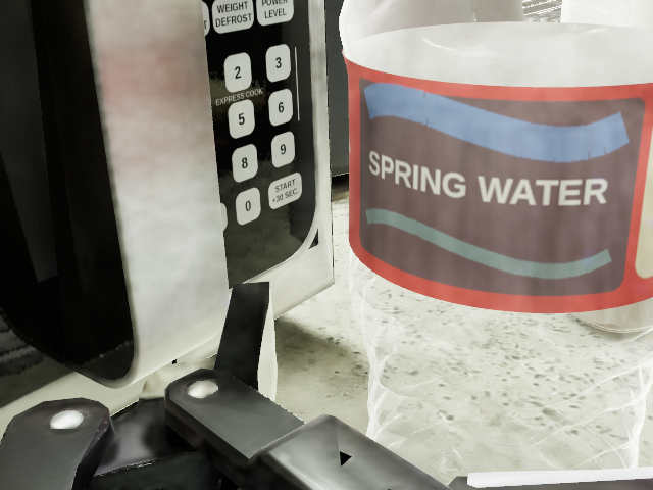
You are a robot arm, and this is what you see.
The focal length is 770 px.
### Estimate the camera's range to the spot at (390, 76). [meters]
0.118

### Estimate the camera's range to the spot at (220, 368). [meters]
0.121

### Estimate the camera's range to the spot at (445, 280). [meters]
0.124

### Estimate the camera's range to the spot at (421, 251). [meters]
0.125

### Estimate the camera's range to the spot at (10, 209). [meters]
0.191

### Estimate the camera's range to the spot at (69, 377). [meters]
0.216

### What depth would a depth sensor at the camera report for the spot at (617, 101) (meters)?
0.108

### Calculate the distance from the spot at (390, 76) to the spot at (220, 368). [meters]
0.052

